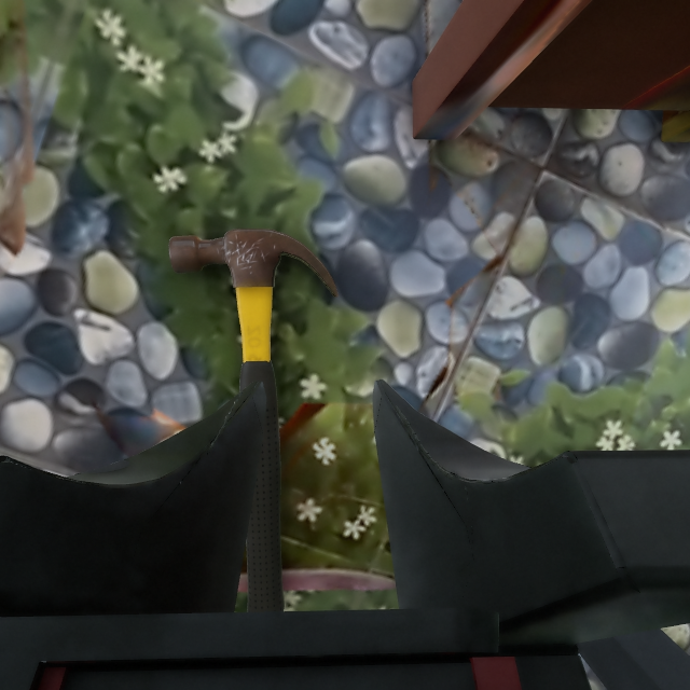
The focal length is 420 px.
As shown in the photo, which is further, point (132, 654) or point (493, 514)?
point (493, 514)

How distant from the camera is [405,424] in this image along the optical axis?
0.100m

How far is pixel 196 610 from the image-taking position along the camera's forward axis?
8.3 cm

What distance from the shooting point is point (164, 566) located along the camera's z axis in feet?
0.220

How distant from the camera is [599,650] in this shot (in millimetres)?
393

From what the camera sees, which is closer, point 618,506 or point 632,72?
point 618,506

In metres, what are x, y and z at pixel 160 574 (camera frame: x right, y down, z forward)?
(-0.029, 0.036, 0.065)

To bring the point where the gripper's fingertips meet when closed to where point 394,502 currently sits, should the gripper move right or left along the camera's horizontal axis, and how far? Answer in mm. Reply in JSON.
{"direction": "right", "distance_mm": 23}

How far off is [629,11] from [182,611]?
324mm

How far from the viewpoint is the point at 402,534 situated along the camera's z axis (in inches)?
4.10

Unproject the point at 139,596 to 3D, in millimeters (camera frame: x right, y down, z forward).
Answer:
(-29, 35, 59)

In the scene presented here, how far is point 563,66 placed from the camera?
0.273 meters

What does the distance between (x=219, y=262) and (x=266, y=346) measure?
0.075 meters

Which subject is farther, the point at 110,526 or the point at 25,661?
the point at 110,526

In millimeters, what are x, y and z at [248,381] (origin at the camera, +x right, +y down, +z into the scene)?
(-77, 29, 337)

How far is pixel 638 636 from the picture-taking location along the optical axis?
1.242 feet

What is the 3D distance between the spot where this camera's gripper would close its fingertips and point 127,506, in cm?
9.1

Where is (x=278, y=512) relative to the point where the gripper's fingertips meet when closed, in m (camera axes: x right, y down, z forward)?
(-0.047, 0.132, 0.213)

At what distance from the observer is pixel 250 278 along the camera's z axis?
0.327 m

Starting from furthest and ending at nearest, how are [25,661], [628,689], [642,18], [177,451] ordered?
1. [628,689]
2. [642,18]
3. [177,451]
4. [25,661]

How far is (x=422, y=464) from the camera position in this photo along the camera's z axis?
8.3 centimetres

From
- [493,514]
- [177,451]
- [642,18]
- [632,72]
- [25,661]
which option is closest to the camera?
[25,661]

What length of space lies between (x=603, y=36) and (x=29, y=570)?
0.337 m

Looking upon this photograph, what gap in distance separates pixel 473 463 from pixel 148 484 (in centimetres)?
5.3

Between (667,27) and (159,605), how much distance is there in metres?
0.350

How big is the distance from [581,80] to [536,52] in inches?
3.12

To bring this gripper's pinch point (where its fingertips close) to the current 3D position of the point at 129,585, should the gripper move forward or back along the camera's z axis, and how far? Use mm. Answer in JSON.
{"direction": "back", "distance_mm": 88}
